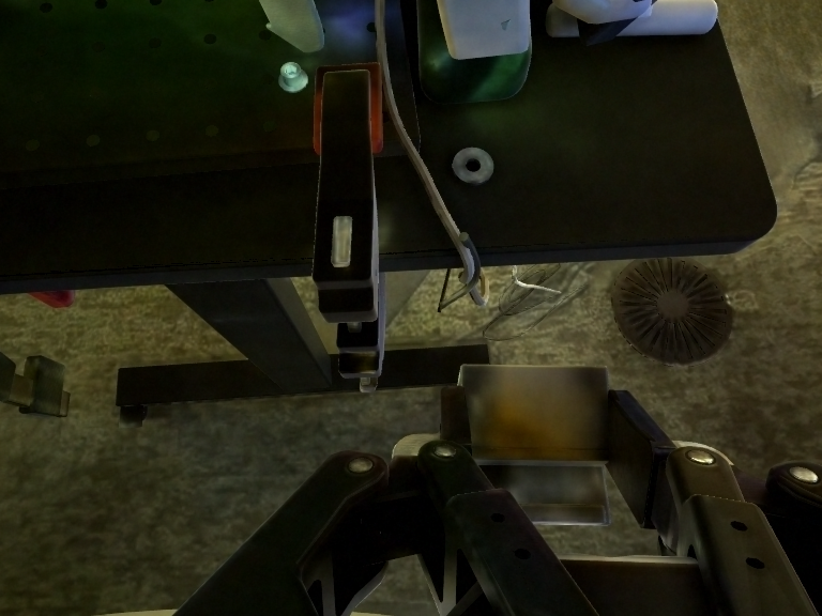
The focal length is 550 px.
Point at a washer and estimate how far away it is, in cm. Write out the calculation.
Pixel: (459, 165)
Edge pixels: (453, 166), (493, 166)
Apparent size = 493 - 453 = 40 px
Actual size ~ 1.9 cm
Depth = focal length * actual size / apparent size = 550 * 1.9 / 40 = 26.1 cm
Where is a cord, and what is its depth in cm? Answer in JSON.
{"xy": [436, 202], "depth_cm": 22.6}
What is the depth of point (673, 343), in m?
0.997
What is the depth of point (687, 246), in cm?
25.2
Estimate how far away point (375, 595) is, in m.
0.859
